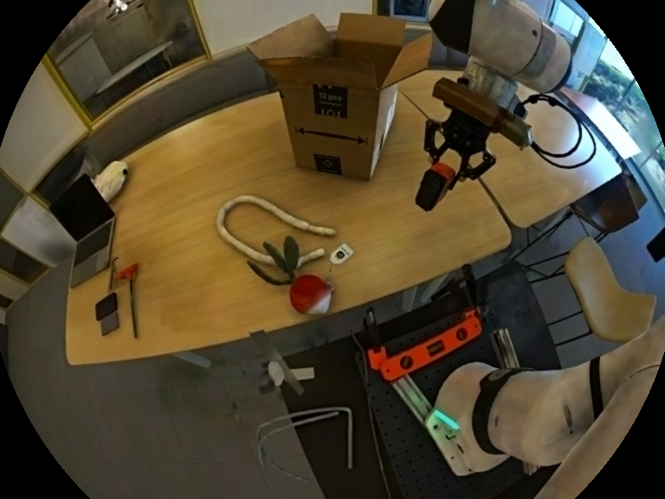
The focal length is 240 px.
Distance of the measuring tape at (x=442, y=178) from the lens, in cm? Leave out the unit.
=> 36.0
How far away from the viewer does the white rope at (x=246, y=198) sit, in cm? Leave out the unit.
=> 57.9
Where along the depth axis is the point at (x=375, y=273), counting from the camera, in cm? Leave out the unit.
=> 49.5
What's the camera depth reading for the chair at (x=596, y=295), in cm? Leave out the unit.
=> 63.8
